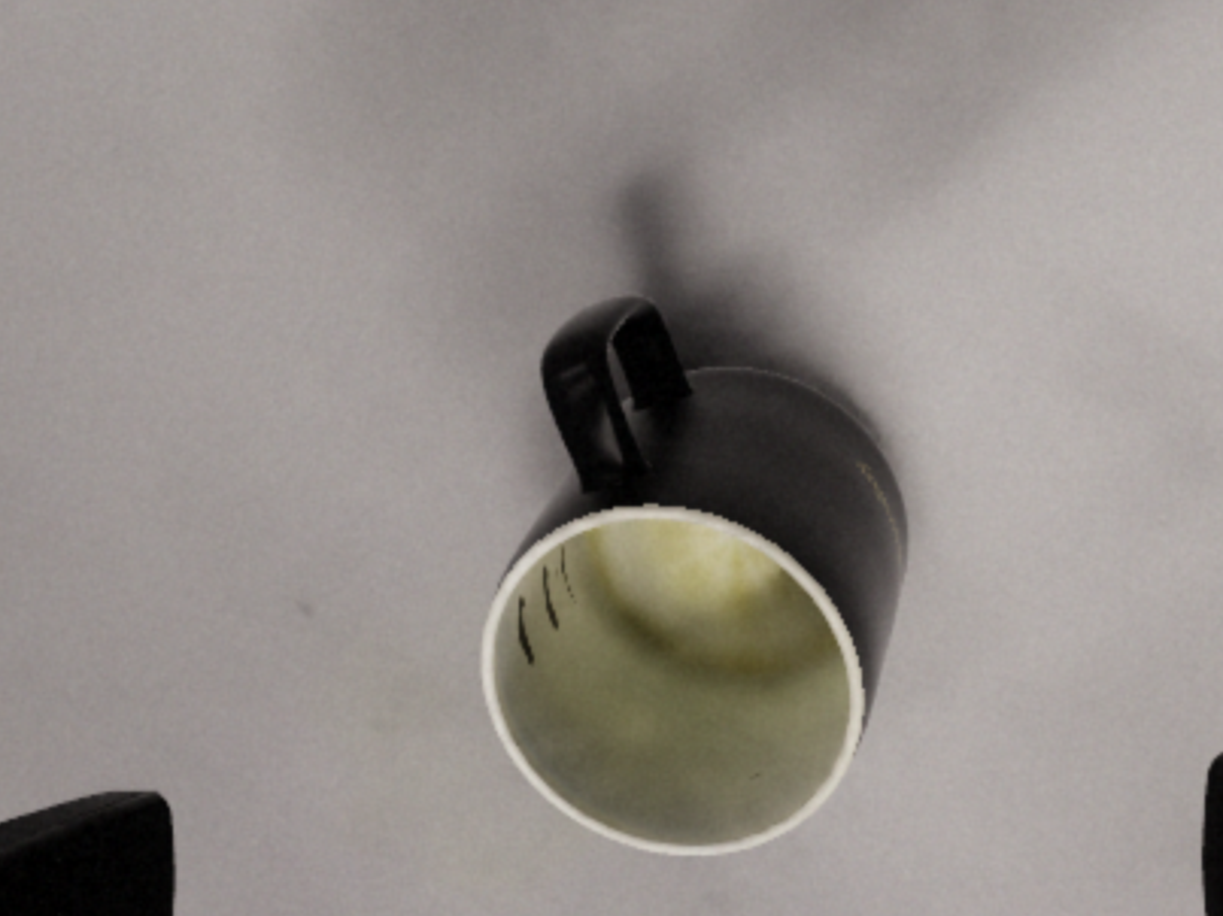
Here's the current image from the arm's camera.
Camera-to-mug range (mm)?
about 308 millimetres

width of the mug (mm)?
about 83 millimetres

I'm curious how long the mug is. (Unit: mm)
about 116 millimetres

